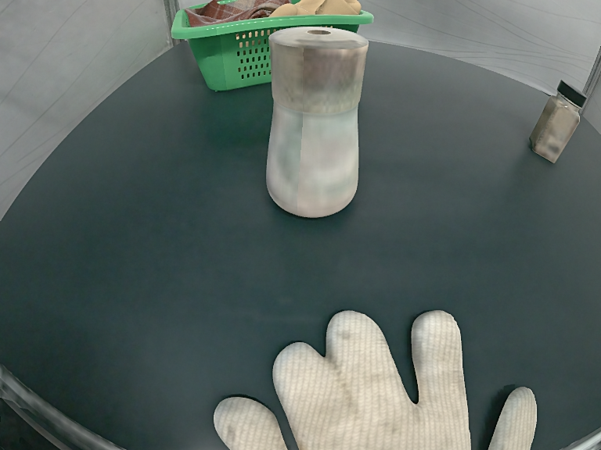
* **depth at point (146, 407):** 110 mm.
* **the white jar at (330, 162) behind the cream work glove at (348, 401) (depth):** 45 mm.
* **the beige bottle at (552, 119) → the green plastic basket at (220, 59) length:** 413 mm.
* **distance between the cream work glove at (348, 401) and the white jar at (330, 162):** 124 mm.
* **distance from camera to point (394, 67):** 394 mm.
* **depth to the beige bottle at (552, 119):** 218 mm.
